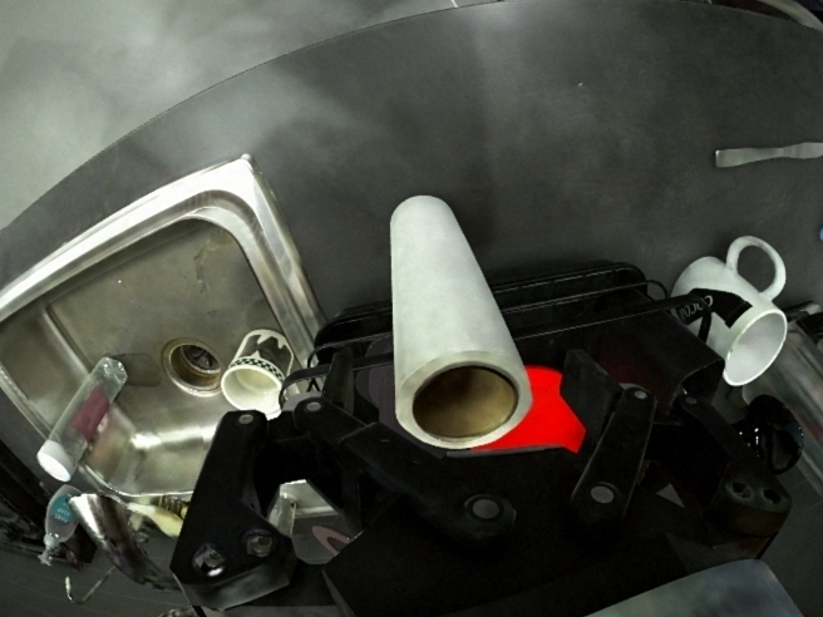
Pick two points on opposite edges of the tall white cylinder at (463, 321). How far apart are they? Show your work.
Actual size ~ 4.9 cm
Edge pixels: (392, 323), (504, 320)
Size in the image = sqrt((504 - 392)**2 + (323 - 320)**2) = 112 px
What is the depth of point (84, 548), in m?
0.65
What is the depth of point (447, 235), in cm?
22.5
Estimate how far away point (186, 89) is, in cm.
91.5
